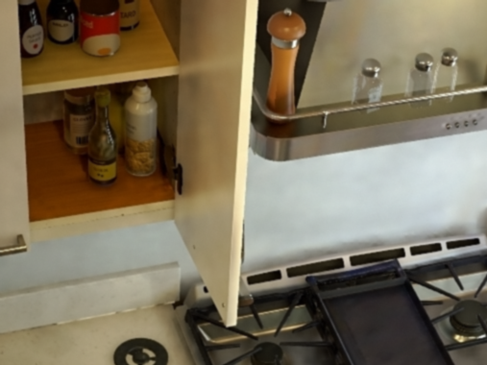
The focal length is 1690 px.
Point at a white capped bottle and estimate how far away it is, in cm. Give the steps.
Pixel: (147, 134)
Opposite edges: (126, 136), (156, 136)
Apparent size = 156 - 126 = 30 px
Real size: about 5.6 cm
Distance from the camera = focal length * real size / apparent size = 1690 * 5.6 / 30 = 315.5 cm
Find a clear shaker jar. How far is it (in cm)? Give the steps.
Pixel: (364, 84)
Opposite edges: (353, 88), (382, 90)
Apparent size = sqrt((382 - 353)^2 + (90 - 88)^2) = 29 px
Real size: about 5.0 cm
Distance from the camera = focal length * real size / apparent size = 1690 * 5.0 / 29 = 291.4 cm
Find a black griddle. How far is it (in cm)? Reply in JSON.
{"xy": [377, 320], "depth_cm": 367.8}
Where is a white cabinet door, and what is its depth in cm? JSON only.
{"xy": [216, 222], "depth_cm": 292.3}
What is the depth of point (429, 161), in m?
3.78
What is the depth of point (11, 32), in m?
2.75
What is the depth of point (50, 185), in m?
3.15
